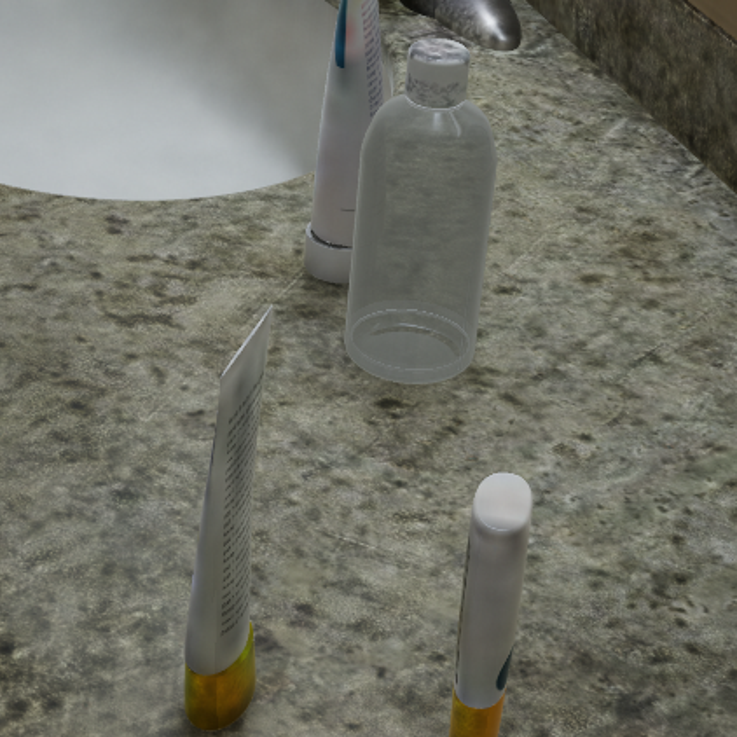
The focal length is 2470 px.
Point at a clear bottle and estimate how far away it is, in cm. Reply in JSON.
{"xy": [439, 208], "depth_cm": 113.3}
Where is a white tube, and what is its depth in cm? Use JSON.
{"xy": [224, 615], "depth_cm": 94.5}
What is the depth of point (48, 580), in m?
1.043
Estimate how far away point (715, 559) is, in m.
1.083
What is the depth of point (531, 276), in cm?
128.4
